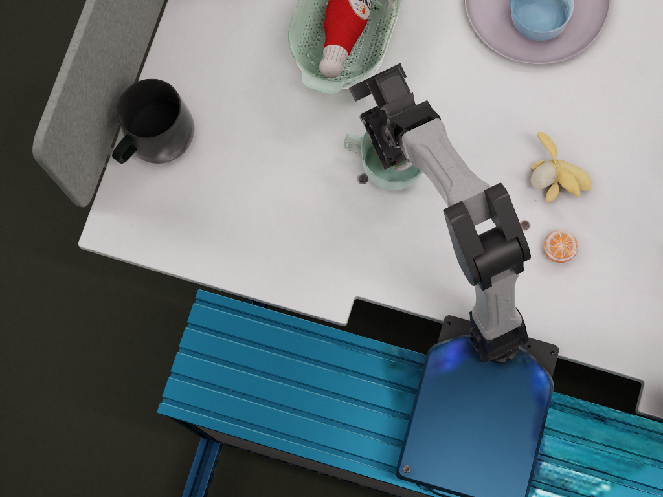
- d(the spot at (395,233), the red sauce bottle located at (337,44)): 1.1 feet
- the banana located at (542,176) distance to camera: 6.8 feet
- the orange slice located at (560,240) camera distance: 6.7 feet
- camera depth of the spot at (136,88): 6.8 feet
